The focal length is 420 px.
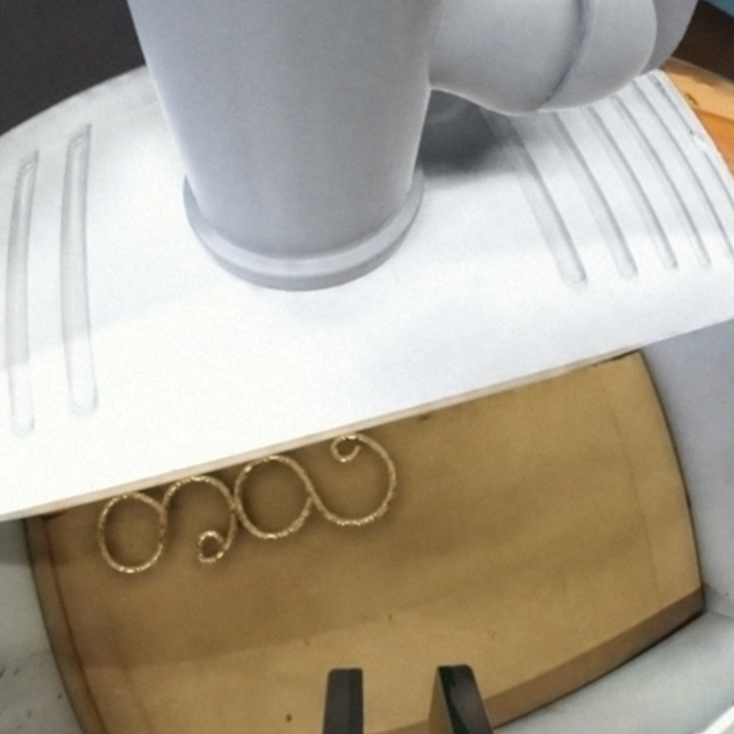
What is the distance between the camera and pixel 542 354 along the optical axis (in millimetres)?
82

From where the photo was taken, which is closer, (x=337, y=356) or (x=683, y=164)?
(x=337, y=356)

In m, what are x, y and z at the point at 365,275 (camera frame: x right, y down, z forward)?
(0.000, -0.018, 0.081)

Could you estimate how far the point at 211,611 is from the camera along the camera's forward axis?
149 millimetres

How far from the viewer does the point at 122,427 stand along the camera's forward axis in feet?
0.234

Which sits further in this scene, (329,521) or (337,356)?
(329,521)

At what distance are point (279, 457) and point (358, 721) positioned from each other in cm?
12.3

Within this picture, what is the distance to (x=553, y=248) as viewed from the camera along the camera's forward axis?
90 mm

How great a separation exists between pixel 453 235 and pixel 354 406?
0.042m

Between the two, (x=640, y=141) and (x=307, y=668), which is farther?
(x=307, y=668)

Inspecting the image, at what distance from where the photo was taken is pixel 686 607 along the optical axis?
0.147 metres

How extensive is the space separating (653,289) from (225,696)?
0.218 metres

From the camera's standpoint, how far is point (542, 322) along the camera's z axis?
0.083 metres

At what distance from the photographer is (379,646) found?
0.473 feet

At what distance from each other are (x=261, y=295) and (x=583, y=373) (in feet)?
0.544

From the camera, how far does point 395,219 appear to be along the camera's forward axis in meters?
0.076

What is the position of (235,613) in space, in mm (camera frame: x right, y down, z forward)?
(-56, 104, 150)
